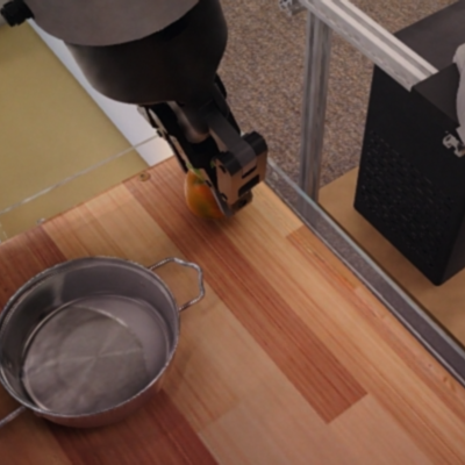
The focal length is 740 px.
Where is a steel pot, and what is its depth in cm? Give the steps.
Position in the image: (66, 372)
Edge pixels: (80, 258), (82, 427)
Size in pixels = sqrt((82 - 80)^2 + (427 - 258)^2) = 169 px
Real size: about 9.8 cm
Distance = focal length * real size / size in pixels = 740 * 9.8 / 169 = 42.9 cm
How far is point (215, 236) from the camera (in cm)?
47.7
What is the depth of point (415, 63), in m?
0.598
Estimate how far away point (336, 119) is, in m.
1.299
